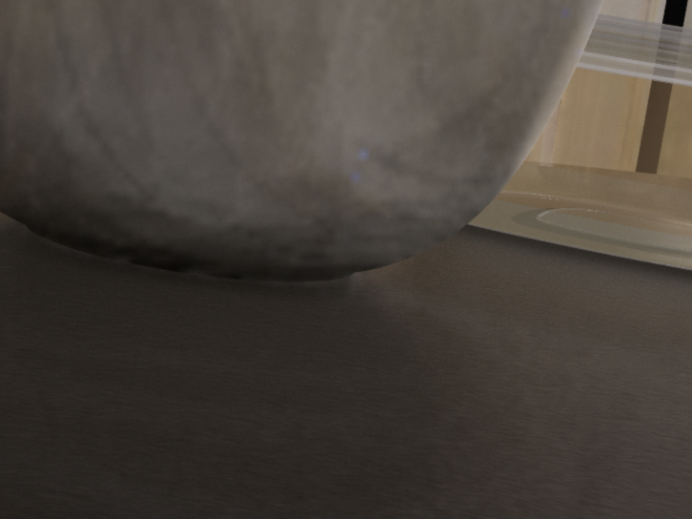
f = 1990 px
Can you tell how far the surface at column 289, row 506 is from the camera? 0.244 m
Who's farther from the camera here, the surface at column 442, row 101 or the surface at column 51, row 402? The surface at column 442, row 101
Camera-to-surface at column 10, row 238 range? 0.407 m
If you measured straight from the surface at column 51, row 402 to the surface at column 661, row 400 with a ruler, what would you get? 0.119 m
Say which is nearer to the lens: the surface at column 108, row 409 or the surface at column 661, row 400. The surface at column 108, row 409
